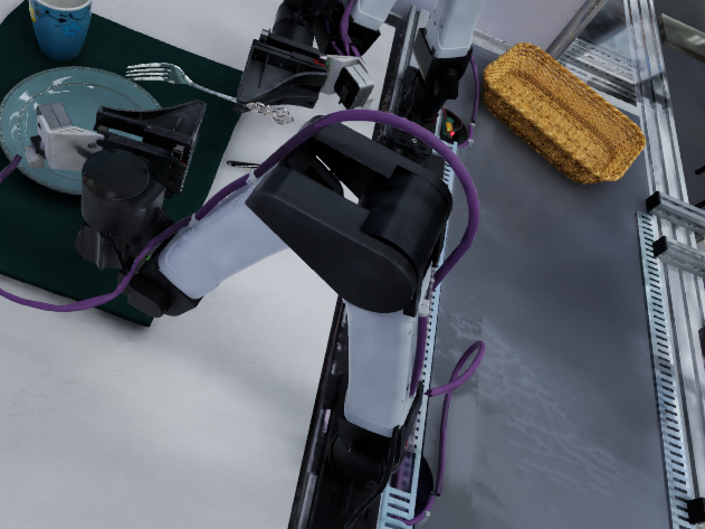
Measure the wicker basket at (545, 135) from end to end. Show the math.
True span ≈ 30.0 cm
Edges: (491, 62), (626, 170)
Span in pixels = √((626 − 491)² + (170 − 62)²) = 173 px
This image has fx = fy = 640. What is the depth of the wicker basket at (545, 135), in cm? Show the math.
Depth = focal length × true span ÷ span in pixels = 640 × 30.0 ÷ 173 = 111.0 cm
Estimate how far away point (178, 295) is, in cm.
58.7
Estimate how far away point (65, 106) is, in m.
0.871
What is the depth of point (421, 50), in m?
0.975
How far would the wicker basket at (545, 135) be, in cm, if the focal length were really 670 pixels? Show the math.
Depth = focal length × true span ÷ span in pixels = 670 × 30.0 ÷ 173 = 116.2 cm
